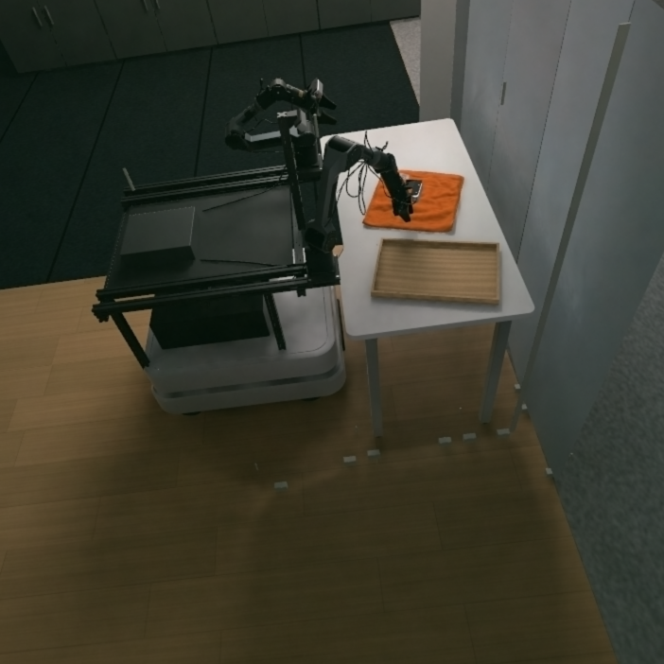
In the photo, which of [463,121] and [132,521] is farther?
[463,121]

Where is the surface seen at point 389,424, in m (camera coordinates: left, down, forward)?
(-0.246, 0.396, 2.425)

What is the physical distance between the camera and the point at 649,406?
92.54 inches

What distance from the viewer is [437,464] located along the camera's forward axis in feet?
7.486

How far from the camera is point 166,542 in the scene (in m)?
2.186

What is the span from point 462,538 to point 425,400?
0.616m

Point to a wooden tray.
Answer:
(480, 301)

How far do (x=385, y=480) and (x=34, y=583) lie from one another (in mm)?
1403

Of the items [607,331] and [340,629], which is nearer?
[607,331]

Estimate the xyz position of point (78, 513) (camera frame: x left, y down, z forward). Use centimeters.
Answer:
(104.0, 74.4, 230.2)

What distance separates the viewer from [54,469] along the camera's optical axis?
2446 mm

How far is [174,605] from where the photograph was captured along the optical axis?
203.1 cm

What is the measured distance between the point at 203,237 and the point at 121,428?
1.005 meters

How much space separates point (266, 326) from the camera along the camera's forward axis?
7.547ft

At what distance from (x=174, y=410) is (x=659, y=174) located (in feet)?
6.468

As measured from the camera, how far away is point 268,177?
2374 millimetres

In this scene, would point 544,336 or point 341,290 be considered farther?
point 544,336

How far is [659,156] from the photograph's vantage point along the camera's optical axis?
48.28 inches
